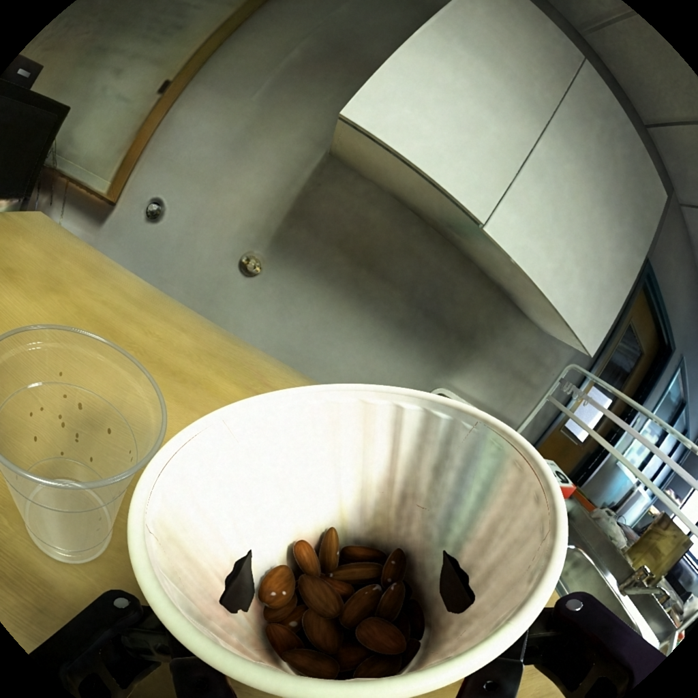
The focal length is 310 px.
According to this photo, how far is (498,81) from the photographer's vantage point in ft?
1.47

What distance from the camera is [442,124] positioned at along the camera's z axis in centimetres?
48.8

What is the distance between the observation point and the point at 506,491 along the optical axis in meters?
0.07

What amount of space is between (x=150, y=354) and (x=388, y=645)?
38.7 centimetres

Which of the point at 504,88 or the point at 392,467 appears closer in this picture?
the point at 392,467

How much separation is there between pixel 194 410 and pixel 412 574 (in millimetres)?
284

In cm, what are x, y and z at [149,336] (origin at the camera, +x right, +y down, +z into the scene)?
(-27.7, -1.7, 36.1)

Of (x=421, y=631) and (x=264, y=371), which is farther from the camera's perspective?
(x=264, y=371)

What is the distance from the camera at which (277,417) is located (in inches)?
4.08

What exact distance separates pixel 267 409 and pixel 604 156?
1.05m

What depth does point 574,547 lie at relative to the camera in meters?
0.57

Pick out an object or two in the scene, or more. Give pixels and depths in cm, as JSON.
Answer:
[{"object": "almond", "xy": [357, 571], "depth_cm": 10.4}, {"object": "wall cabinet door", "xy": [466, 54], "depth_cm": 41.9}, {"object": "transparent cup", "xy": [65, 499], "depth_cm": 6.8}]

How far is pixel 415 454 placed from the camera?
0.11 m

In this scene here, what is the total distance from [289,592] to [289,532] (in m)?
0.03

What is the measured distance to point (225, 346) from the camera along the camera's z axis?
484 mm

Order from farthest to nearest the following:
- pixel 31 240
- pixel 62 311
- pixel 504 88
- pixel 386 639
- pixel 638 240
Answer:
pixel 638 240, pixel 504 88, pixel 31 240, pixel 62 311, pixel 386 639

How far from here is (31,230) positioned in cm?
31.3

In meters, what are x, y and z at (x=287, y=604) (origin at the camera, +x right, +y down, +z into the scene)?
(-0.025, 0.102, 0.090)
